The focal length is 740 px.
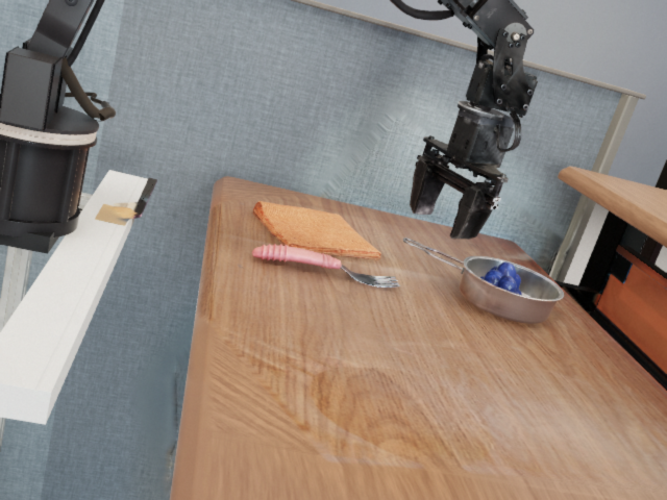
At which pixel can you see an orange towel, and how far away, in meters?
(309,227), 0.767 meters

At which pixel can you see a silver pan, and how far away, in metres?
(489,300), 0.682 metres

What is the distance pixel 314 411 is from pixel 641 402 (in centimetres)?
29.6

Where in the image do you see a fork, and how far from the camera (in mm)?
[258, 253], 656 mm

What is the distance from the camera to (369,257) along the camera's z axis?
2.440 feet

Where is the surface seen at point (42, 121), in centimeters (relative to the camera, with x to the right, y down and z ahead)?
(-20.0, -8.9, 51.0)

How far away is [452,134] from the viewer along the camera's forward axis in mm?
648

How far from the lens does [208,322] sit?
1.716ft

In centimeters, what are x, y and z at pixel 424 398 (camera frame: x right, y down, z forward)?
(6.2, 10.1, 50.2)

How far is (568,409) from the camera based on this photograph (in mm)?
545

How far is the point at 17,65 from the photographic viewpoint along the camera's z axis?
0.494 meters

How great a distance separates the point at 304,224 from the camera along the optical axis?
773 mm

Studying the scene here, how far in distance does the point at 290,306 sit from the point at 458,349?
0.455ft

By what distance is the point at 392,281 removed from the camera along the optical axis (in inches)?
27.63

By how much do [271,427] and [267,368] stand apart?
0.221 ft

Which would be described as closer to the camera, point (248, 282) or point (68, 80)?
point (68, 80)

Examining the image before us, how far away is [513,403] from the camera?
530mm

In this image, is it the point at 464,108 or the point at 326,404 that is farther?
the point at 464,108

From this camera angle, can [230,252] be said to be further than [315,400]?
Yes

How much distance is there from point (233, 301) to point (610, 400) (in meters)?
0.303
